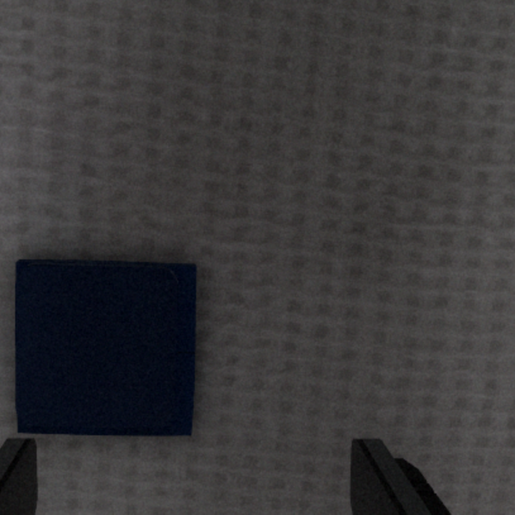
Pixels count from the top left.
**Tell me if the dark blue block at (93, 352) is wider than 9 cm. Write 1 for yes and 0 for no.**
0

**Find the depth of the dark blue block at (93, 352). Reply in plain English.**
The camera is 20.2 cm from the dark blue block at (93, 352).

